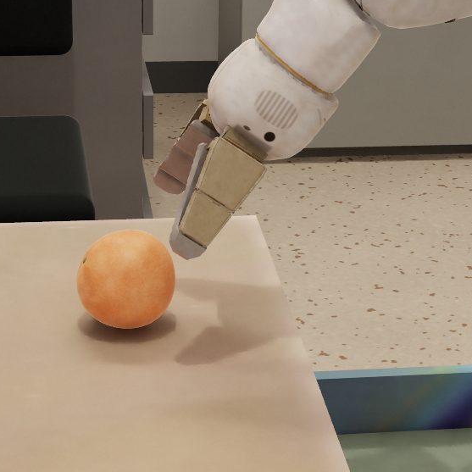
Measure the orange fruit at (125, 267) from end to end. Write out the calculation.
True span ≈ 7.8 cm
Opposite edges: (125, 229), (125, 328)
Span in the image = 328 - 229 = 99 px
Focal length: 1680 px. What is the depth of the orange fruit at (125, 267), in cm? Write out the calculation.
Depth = focal length × true span / span in the image = 1680 × 7.8 / 99 = 132.4 cm
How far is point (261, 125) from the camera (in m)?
1.264
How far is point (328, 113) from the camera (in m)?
1.288
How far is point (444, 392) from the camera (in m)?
1.626
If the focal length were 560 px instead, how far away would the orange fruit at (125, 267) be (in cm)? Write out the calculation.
Depth = focal length × true span / span in the image = 560 × 7.8 / 99 = 44.1 cm
